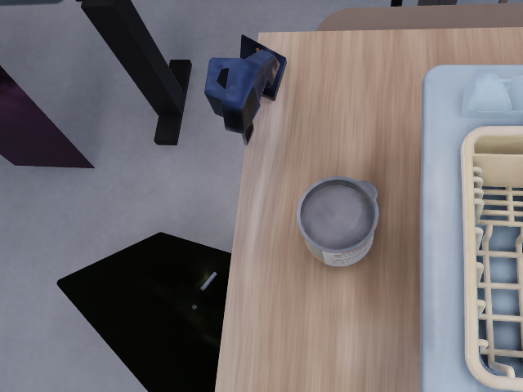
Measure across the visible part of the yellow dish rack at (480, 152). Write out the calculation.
Physical span ≈ 18.5 cm
Opposite edges: (491, 125), (491, 387)
Span in pixels = 387 − 125 = 262 px
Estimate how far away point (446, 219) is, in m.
0.36
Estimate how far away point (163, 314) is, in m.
0.97
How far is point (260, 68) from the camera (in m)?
0.45
